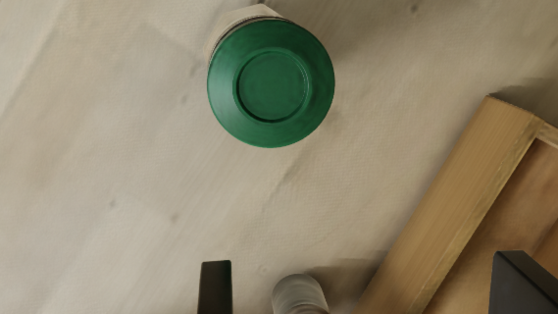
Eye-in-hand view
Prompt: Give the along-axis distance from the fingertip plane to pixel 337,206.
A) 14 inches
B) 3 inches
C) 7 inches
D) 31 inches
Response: C)

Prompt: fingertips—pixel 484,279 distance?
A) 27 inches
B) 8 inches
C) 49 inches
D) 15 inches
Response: B)

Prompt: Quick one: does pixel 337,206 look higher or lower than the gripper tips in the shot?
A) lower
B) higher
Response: B)

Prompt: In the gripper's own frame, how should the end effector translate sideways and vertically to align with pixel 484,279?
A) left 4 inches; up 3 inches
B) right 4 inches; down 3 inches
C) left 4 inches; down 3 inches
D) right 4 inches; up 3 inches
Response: B)

